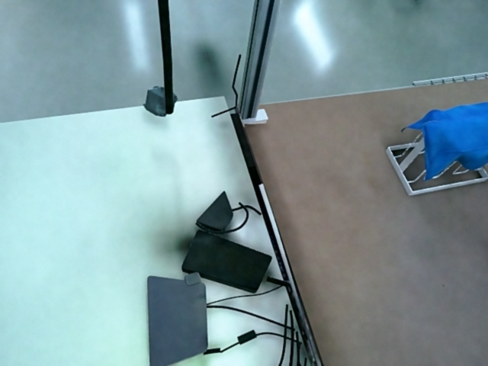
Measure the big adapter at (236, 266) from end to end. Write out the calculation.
True size ≈ 15.7 cm
Opposite edges: (188, 249), (263, 277)
Size in pixels = √((263 - 188)² + (277 - 249)²) = 80 px
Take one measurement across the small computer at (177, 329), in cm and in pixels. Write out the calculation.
True size ≈ 14.2 cm
Opposite edges: (176, 279), (179, 362)
Size in pixels = √((179 - 176)² + (362 - 279)²) = 83 px
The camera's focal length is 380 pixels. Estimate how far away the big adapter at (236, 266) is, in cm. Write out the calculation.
Distance from the camera = focal length · true size / size in pixels = 380 · 15.7 / 80 = 74.6 cm
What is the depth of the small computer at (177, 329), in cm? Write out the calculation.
Distance from the camera = focal length · true size / size in pixels = 380 · 14.2 / 83 = 65.0 cm
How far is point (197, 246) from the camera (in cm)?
75.4
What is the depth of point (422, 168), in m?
0.959
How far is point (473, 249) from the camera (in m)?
0.858
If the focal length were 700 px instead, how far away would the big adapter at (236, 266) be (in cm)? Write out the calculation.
Distance from the camera = focal length · true size / size in pixels = 700 · 15.7 / 80 = 137.4 cm
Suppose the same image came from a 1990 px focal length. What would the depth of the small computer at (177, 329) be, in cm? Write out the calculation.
Distance from the camera = focal length · true size / size in pixels = 1990 · 14.2 / 83 = 340.5 cm
